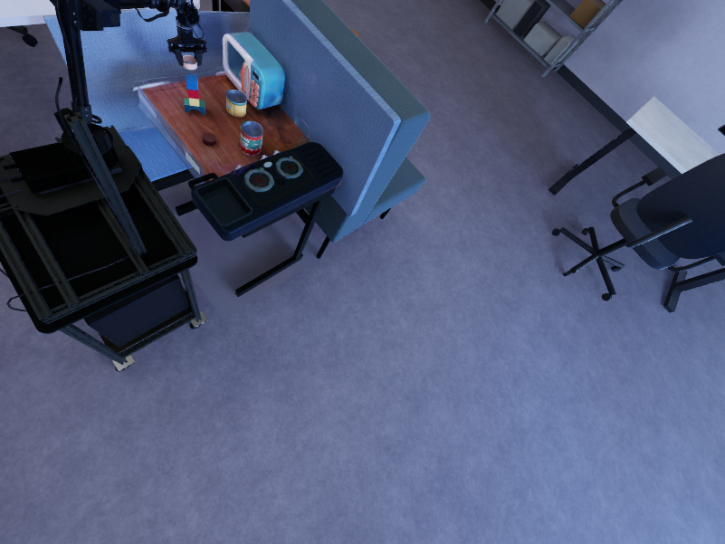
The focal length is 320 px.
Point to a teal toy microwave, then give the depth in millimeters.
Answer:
(269, 78), 996 millimeters

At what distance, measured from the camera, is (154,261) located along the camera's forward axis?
2.634ft

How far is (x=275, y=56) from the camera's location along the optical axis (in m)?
1.035

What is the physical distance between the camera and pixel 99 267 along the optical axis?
75.0cm

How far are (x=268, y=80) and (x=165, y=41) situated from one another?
16.59 inches

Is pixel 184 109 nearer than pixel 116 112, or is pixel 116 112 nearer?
pixel 184 109

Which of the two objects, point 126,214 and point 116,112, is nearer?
point 126,214

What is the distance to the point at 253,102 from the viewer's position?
3.494ft

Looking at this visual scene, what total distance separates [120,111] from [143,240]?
66.0 cm

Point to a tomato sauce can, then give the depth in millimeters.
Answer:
(247,146), 974 millimeters

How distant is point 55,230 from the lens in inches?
29.38

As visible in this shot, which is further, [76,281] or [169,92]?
[169,92]

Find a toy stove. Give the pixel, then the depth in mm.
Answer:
(230,195), 912 mm

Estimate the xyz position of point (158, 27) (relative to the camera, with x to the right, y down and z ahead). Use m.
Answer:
(-0.686, -0.823, 1.009)

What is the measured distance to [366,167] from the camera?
1.006 metres

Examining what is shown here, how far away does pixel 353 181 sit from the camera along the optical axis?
108.4cm

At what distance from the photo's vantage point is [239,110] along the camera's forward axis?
1034 millimetres

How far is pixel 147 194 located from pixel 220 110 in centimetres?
41.0

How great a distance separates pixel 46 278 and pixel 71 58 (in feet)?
1.565

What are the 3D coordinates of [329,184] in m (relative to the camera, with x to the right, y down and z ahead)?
(-0.112, -0.291, 1.031)
